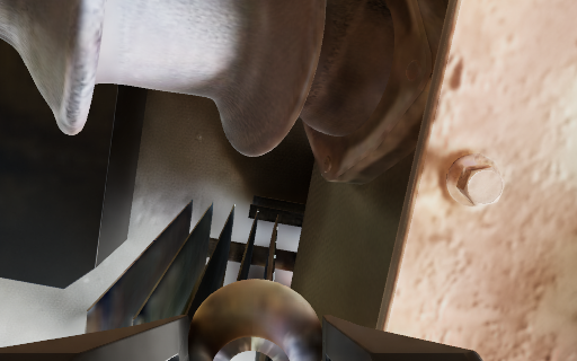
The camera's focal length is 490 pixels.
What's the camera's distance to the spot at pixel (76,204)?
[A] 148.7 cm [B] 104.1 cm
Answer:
B
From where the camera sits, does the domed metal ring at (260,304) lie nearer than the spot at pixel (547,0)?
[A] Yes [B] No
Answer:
A
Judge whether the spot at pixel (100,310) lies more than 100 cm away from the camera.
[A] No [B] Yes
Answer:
A
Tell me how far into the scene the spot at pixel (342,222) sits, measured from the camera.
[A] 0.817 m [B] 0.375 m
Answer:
B
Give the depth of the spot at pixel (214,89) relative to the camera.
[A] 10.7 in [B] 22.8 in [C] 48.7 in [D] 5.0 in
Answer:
A
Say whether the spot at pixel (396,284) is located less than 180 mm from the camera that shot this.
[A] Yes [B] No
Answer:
B
